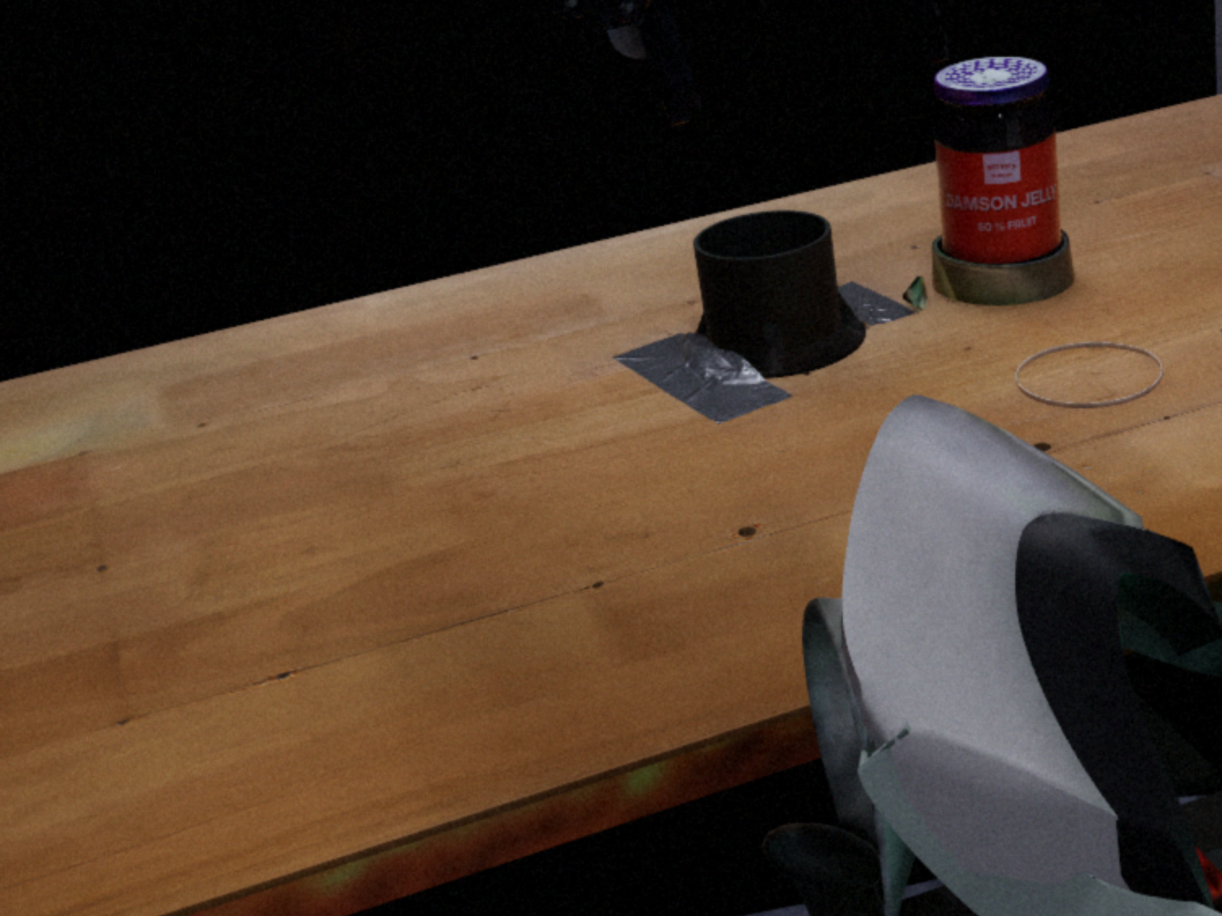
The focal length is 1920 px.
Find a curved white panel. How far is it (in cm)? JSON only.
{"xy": [1040, 711], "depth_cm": 45.7}
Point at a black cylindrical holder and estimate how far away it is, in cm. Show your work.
Position in the image: (723, 363)
Endpoints: (648, 380), (834, 253)
Apparent size = √((834 − 648)² + (380 − 253)²) = 225 px
Actual size ≈ 12.9 cm
Distance from the camera = focal length × actual size / apparent size = 1920 × 12.9 / 225 = 110.1 cm
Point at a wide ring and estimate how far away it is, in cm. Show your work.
Position in the image: (1004, 282)
Endpoints: (932, 271), (1073, 266)
Apparent size = √((1073 − 932)² + (271 − 266)²) = 141 px
Actual size ≈ 8.5 cm
Distance from the camera = focal length × actual size / apparent size = 1920 × 8.5 / 141 = 115.7 cm
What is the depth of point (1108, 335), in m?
1.09
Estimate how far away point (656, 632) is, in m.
0.85
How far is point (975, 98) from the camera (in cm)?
109.3
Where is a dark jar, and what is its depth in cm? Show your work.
Position in the image: (1009, 178)
Endpoints: (993, 106), (1004, 265)
Apparent size = √((1004 − 993)² + (265 − 106)²) = 159 px
Actual size ≈ 9.5 cm
Distance from the camera = focal length × actual size / apparent size = 1920 × 9.5 / 159 = 114.7 cm
